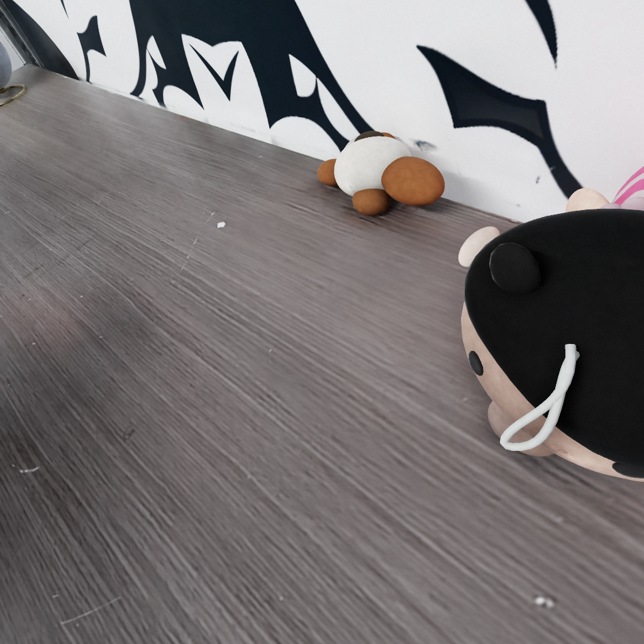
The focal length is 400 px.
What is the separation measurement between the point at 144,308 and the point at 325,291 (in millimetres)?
133

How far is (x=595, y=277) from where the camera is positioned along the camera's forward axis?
0.131 metres

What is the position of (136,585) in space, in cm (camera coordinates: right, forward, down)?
(-8.4, 18.4, 12.0)

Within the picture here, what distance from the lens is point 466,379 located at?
20.9 centimetres

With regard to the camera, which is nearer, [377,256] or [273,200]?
[377,256]

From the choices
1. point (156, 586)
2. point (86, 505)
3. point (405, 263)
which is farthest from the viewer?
point (405, 263)

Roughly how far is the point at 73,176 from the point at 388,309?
1.296ft

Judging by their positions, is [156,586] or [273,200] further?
[273,200]

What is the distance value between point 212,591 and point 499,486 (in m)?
0.133

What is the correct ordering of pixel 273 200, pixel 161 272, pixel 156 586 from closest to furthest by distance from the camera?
1. pixel 156 586
2. pixel 161 272
3. pixel 273 200

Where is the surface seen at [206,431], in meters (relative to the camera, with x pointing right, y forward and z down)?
(-0.064, 0.223, 0.060)

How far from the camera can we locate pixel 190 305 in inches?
11.20

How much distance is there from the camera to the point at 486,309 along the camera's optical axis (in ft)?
0.514

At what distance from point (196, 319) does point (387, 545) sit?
18.1 cm

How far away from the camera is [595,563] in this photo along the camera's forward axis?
15.5 centimetres

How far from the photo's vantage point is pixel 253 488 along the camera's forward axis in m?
0.199

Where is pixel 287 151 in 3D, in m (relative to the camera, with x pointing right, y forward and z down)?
(-0.033, 0.383, -0.162)

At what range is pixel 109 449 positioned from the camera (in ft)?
0.752

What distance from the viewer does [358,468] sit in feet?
0.637

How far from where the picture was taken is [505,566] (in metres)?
0.160

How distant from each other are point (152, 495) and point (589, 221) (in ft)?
0.758

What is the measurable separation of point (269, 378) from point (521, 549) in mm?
145

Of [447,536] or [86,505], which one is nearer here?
[447,536]
